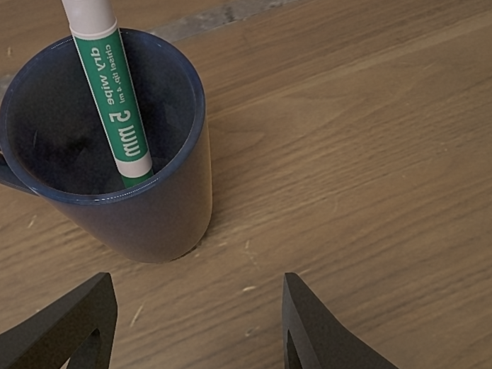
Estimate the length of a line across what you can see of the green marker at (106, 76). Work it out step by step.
Actual size ~ 1.8 cm
Opposite edges: (88, 82), (129, 70)
Apparent size = sqrt((129 - 88)**2 + (82 - 70)**2) = 43 px
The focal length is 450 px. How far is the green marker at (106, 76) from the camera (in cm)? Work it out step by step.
Distance = focal length * actual size / apparent size = 450 * 1.8 / 43 = 18.8 cm
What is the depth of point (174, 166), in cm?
16.3
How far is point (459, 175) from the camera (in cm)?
27.3
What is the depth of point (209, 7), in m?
0.323
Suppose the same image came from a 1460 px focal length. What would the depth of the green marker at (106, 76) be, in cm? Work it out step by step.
Distance = focal length * actual size / apparent size = 1460 * 1.8 / 43 = 61.1 cm
